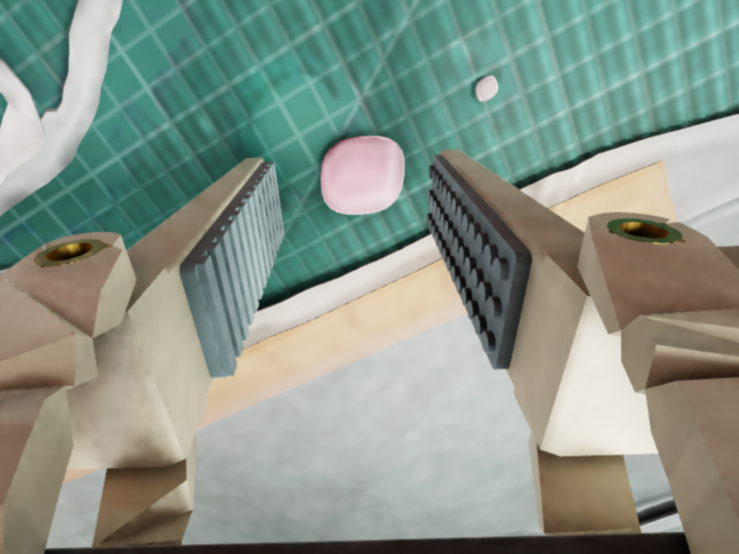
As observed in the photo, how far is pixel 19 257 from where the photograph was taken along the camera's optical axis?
0.124 meters

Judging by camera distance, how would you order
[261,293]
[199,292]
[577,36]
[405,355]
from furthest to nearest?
[405,355], [577,36], [261,293], [199,292]

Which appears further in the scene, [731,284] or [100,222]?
[100,222]

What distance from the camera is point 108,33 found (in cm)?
9.6

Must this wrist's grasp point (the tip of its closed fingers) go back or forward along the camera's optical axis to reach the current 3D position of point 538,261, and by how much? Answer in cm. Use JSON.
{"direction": "back", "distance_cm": 5.2}

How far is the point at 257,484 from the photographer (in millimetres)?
167

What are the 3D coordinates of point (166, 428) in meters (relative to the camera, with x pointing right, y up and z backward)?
(-0.023, -0.017, -0.044)

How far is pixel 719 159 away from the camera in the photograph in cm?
11.9

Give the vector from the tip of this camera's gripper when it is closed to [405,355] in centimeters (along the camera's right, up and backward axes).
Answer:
(1.7, -4.9, -4.5)

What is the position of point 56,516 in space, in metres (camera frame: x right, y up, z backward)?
(-0.146, -0.112, -0.176)

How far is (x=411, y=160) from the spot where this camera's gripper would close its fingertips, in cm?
2.8

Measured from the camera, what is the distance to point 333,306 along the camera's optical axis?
0.134 meters

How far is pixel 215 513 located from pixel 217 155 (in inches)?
6.38

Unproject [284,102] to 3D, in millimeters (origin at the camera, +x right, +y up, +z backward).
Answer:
(-24, 49, -108)

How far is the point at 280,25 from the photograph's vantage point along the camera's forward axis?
0.329ft

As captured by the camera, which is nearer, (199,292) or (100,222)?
(199,292)

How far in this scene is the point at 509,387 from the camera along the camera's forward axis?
0.495 feet

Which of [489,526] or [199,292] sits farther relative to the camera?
[489,526]

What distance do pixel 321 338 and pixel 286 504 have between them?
0.088 metres

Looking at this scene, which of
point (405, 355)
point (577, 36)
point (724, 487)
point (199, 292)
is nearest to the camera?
point (724, 487)

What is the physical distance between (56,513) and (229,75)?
209 millimetres

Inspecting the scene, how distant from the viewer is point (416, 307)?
0.136 metres

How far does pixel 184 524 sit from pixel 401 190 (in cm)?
9.9

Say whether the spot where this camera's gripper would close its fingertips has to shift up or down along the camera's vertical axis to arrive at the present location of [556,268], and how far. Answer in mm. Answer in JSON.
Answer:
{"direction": "down", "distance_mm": 20}

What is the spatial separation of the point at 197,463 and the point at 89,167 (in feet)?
0.407

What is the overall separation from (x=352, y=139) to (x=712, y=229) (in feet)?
0.381

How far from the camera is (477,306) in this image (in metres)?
0.064
